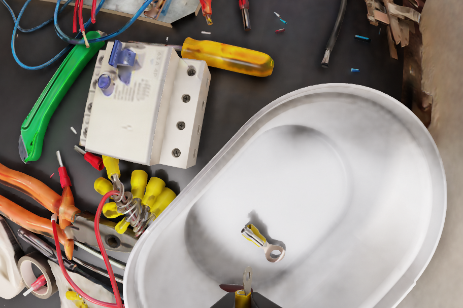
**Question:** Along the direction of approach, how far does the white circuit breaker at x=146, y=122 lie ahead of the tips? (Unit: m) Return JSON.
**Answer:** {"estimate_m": 0.053}

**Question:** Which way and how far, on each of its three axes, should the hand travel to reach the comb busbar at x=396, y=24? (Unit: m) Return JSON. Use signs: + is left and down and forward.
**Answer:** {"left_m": -0.143, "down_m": -0.174, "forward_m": 0.086}

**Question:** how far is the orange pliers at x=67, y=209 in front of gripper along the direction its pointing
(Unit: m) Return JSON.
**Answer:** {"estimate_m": 0.104}

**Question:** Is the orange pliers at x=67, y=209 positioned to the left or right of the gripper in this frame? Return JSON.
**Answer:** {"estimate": "left"}

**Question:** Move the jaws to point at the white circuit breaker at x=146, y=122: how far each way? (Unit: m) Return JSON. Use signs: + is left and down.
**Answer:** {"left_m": 0.056, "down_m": -0.081}

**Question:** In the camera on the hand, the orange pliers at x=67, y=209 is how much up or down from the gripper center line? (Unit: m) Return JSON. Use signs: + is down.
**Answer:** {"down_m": -0.007}

